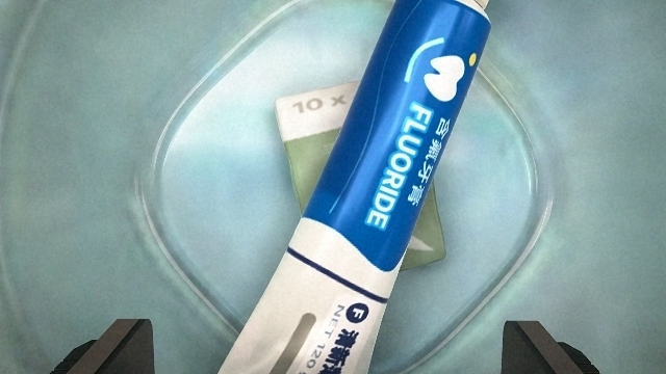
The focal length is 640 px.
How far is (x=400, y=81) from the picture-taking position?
208mm

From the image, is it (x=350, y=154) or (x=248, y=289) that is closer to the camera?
(x=350, y=154)

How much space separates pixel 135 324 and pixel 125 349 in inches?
0.45

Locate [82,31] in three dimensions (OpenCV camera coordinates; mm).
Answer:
(-81, -50, 205)

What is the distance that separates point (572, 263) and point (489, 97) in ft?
0.252

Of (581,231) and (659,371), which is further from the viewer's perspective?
(581,231)

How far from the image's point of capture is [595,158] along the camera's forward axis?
0.257 meters

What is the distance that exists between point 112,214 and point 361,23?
0.415 feet

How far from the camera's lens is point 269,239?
0.858 ft

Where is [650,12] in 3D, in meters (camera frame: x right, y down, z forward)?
(0.105, -0.058, 0.210)

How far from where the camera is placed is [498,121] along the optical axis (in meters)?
0.271

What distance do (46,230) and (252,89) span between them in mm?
97

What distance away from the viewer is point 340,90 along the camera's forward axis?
24.5 centimetres

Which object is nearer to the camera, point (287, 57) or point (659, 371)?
point (659, 371)

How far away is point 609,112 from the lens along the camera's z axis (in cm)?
24.5

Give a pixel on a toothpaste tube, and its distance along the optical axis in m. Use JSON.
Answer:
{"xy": [369, 230], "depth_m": 0.210}

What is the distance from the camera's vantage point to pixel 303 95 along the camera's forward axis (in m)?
0.244

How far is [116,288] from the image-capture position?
0.767 feet
